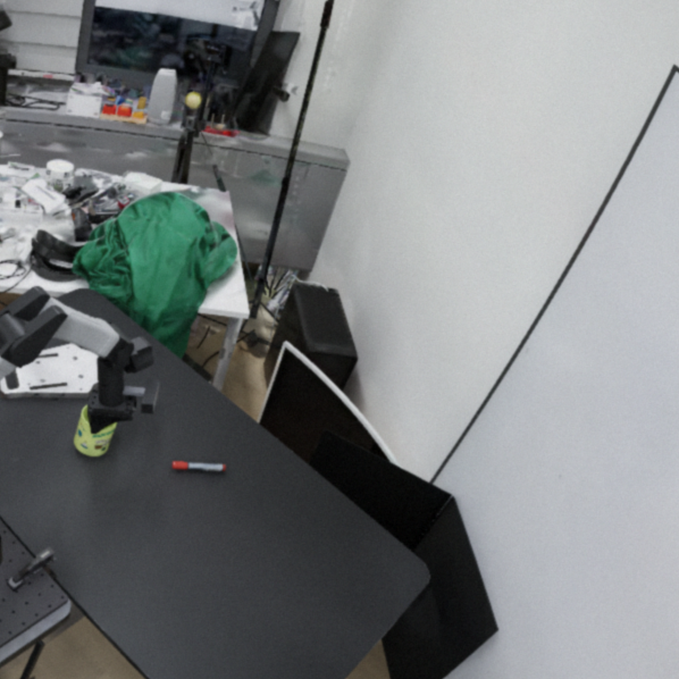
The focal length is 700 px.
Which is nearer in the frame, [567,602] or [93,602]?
[93,602]

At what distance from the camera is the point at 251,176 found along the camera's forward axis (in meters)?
3.208

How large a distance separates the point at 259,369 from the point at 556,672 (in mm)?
1984

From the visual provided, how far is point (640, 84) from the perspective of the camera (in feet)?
4.910

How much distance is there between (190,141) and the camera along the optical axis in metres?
2.589

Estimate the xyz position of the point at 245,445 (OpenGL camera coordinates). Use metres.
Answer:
(-0.233, -0.266, -1.733)

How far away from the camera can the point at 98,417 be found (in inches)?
56.67

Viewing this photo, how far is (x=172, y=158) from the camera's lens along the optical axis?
10.052ft

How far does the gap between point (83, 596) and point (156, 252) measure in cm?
108.9

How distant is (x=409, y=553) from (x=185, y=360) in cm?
164.0

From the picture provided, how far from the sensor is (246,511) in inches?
62.13

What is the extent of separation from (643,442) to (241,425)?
982mm

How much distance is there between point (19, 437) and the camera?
1509 mm

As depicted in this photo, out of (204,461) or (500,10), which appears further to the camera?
(500,10)

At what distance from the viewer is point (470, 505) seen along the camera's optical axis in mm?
1975

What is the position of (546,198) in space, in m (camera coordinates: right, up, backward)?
(0.565, 0.383, -1.831)

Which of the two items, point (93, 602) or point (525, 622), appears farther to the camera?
point (525, 622)
